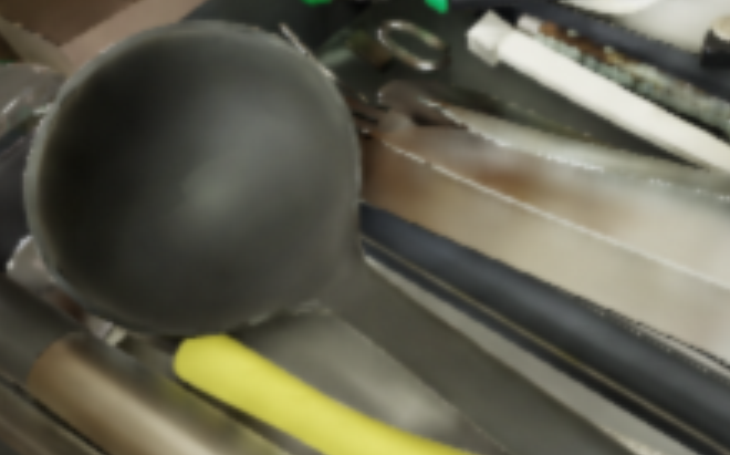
From this vantage point, how far off is pixel 21,347?
approx. 17.9 centimetres

From this vantage point, how far off is the black ladle seen at 154,134?
approx. 21.7 centimetres

From this vantage point, how far off is pixel 260,144?
approx. 22.7 centimetres

From this vantage point, how far off is pixel 24,337?
approx. 18.0 centimetres

